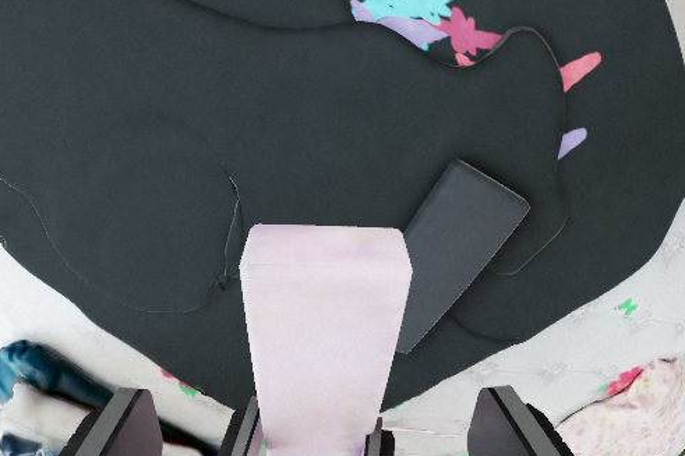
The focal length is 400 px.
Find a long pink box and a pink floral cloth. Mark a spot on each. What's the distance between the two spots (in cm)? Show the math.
Long pink box: pixel (336, 381), depth ≈ 14.1 cm
Pink floral cloth: pixel (652, 412), depth ≈ 38.5 cm
Difference across the image ≈ 50.0 cm
Depth difference = 38.5 - 14.1 = 24.4 cm
Straight-line distance = sqrt(difference across the image^2 + depth difference^2) = sqrt(50.0^2 + 24.4^2) = 55.6 cm
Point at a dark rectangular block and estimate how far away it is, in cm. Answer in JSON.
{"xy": [455, 237], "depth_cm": 26.2}
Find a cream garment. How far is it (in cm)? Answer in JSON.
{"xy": [53, 420], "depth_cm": 37.3}
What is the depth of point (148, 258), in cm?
29.1
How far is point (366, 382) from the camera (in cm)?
14.1
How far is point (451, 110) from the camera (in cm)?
21.8
